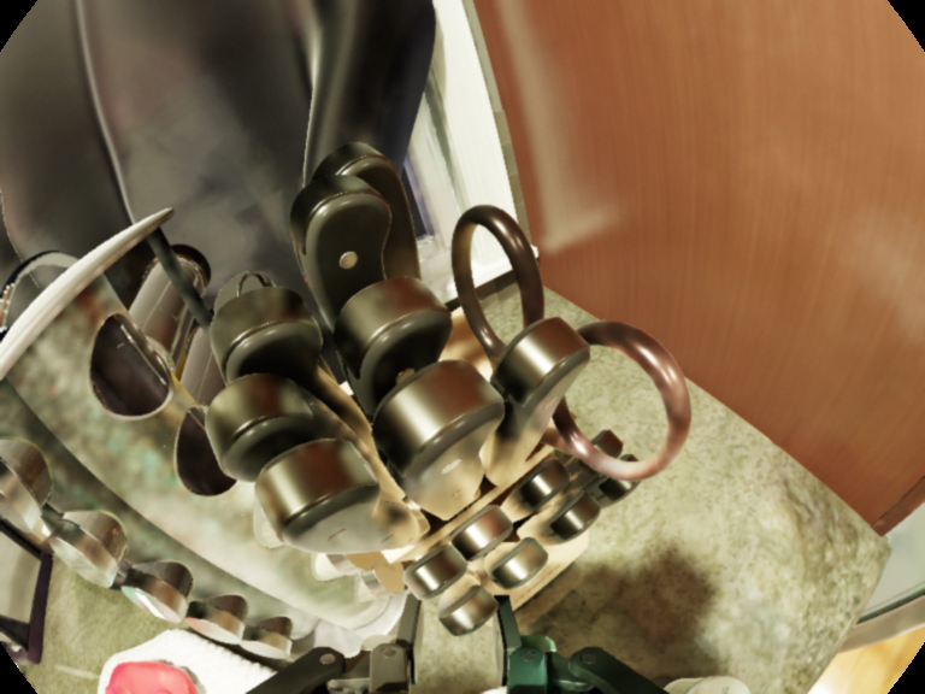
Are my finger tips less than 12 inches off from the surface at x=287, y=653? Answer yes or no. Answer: Yes
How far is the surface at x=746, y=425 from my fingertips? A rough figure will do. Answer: About 14 inches.
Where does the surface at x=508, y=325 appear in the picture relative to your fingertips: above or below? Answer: In the picture, the surface at x=508, y=325 is above the fingertips.
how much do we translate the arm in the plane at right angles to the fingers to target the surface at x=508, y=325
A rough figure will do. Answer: It needs 3 inches right and 7 inches up.
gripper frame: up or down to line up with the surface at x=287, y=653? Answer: It's down in the gripper's frame.
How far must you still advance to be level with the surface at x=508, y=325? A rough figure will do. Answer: 16 inches ahead.
